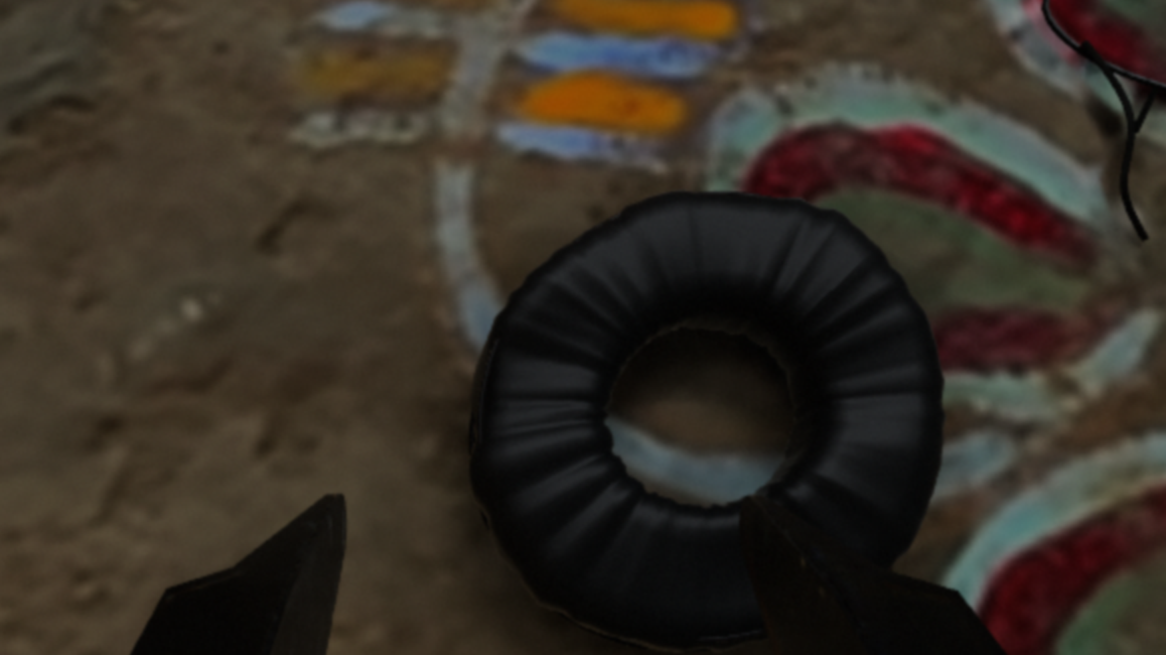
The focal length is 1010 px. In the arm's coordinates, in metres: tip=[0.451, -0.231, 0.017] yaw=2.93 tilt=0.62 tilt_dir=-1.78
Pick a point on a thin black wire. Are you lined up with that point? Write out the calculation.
Thin black wire: pixel (1100, 61)
Spot straight below the gripper: (531, 537)
Gap right in the image ≈ 0.117 m
Gap up in the image ≈ 0.099 m
Image right, in the arm's axes = (cos(yaw), sin(yaw)) = (cos(2.93), sin(2.93)) = (-0.978, 0.210)
Image up, in the arm's axes = (-sin(yaw), cos(yaw)) = (-0.210, -0.978)
Move = gap right × image right + gap up × image up = 0.117 × (-0.978, 0.210) + 0.099 × (-0.210, -0.978) = (-0.135, -0.072) m
Target = tip + move = (0.451, -0.231) + (-0.135, -0.072) = (0.316, -0.303) m
Distance to move = √((-0.135)² + (-0.072)²) = 0.153 m
Lined up (within 0.02 m)? 0.153 ≥ 0.02, so no
